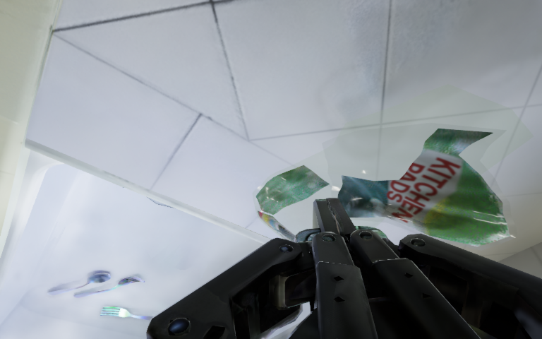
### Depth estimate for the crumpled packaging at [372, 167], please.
The crumpled packaging at [372, 167] sits about 15.1 cm away.

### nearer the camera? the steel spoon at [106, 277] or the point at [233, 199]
The point at [233, 199], it seems.

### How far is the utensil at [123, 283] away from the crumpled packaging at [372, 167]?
Straight line: 80.2 cm.

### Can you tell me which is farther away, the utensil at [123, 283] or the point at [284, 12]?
The utensil at [123, 283] is the more distant one.

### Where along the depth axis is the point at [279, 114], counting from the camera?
Roughly 26.2 cm from the viewpoint.

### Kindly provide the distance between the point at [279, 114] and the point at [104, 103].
I get 13.3 cm.

